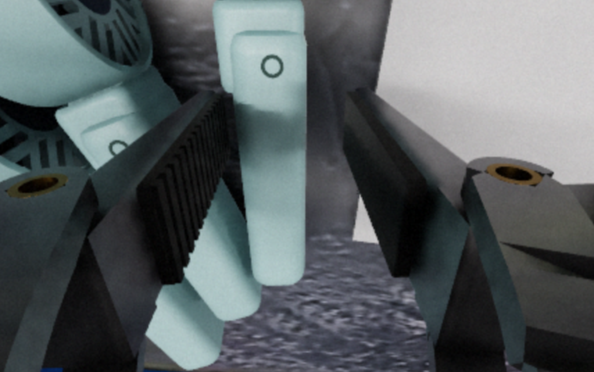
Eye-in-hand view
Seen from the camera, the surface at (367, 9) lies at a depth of 5.3 inches.
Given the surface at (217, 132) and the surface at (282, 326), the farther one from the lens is the surface at (282, 326).
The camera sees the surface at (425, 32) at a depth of 5.4 inches.
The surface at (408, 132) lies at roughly 2.7 inches from the camera.
